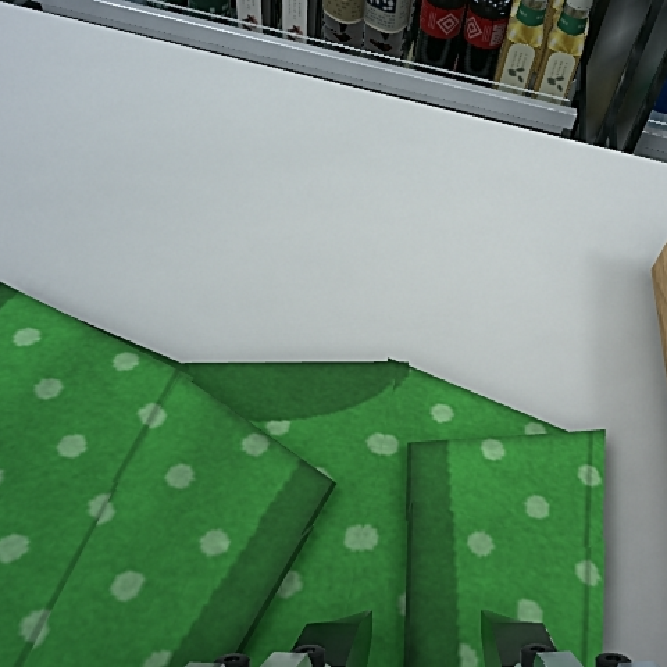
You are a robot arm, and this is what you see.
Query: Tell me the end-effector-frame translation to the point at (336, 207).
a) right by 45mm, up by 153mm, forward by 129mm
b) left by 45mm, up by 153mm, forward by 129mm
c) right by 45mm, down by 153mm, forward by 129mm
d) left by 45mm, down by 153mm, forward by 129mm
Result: b) left by 45mm, up by 153mm, forward by 129mm
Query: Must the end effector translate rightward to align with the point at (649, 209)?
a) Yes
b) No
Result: a) Yes
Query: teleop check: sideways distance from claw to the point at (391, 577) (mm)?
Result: Left by 11mm
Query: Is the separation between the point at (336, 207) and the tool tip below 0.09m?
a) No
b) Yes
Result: a) No
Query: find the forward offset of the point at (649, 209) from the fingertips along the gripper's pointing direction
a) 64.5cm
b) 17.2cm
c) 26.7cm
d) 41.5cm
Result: b) 17.2cm
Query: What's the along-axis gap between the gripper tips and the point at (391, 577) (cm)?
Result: 2.5cm
